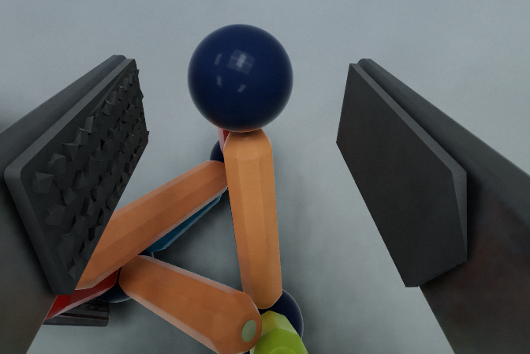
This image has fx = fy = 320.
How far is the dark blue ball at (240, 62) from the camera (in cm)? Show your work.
Actual span ≈ 3.2 cm
Endpoints: (240, 23), (240, 131)
Apparent span = 131 - 23 = 108 px
Distance = focal length · actual span / apparent span = 320 · 3.2 / 108 = 9.5 cm
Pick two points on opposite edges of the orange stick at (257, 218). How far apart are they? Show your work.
Actual span ≈ 1.7 cm
Endpoints: (232, 221), (276, 217)
Apparent span = √((276 - 232)² + (221 - 217)²) = 44 px
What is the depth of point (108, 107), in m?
0.064
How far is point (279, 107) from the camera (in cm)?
9.8
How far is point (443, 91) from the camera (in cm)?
20.4
